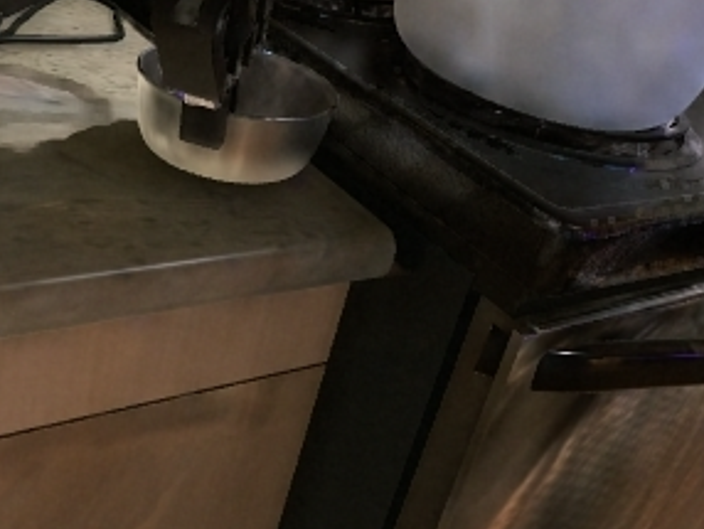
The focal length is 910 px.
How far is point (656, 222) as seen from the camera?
0.473 m

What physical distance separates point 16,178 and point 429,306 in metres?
0.231

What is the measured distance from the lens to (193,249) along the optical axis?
1.426ft

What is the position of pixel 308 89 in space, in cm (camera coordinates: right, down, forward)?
(-2.5, -10.2, 52.4)

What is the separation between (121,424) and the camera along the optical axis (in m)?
0.501

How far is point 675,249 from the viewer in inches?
19.62

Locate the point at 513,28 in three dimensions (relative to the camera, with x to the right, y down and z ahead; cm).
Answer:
(8.8, -13.0, 50.0)

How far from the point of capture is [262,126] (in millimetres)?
444

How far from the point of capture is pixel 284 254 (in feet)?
1.513

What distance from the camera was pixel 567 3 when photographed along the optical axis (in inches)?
18.90

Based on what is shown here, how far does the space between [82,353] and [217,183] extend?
0.119 metres

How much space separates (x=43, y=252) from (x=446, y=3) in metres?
0.269

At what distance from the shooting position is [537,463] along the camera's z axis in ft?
1.733

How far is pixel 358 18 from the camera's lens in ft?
2.332

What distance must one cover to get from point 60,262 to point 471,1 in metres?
0.267

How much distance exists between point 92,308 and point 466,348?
20.1cm

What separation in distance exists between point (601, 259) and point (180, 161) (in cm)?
21.5

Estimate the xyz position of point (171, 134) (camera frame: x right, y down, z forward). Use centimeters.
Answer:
(-9.1, -6.6, 45.1)
